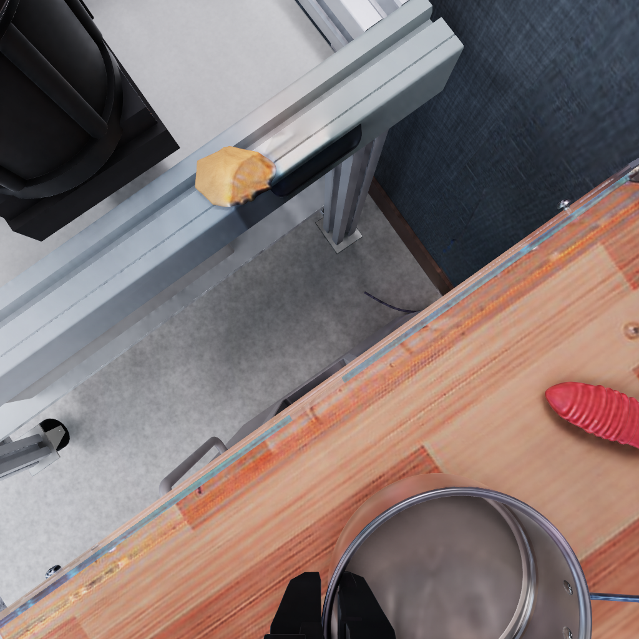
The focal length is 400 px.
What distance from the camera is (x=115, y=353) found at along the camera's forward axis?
0.562 metres

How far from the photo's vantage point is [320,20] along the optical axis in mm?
254

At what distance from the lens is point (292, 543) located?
0.638 ft

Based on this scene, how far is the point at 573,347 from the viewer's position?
0.658ft

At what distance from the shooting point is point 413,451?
19.7 cm

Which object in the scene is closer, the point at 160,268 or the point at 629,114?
the point at 160,268

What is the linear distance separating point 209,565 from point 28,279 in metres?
0.175

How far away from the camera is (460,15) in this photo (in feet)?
1.084

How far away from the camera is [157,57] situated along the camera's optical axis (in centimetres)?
26.2

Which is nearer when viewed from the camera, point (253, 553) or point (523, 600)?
point (523, 600)

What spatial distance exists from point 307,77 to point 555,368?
202mm

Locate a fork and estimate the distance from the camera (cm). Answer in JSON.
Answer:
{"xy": [601, 409], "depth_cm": 18.4}

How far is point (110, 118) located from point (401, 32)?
16.3 cm

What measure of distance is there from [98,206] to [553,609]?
315 mm

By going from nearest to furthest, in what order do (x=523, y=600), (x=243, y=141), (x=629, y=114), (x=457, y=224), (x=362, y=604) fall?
(x=362, y=604)
(x=523, y=600)
(x=243, y=141)
(x=629, y=114)
(x=457, y=224)

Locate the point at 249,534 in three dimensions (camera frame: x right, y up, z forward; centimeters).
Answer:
(-3.4, -10.5, 19.5)

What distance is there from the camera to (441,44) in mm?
222

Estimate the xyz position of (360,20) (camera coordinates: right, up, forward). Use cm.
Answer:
(2.3, 16.6, 22.2)
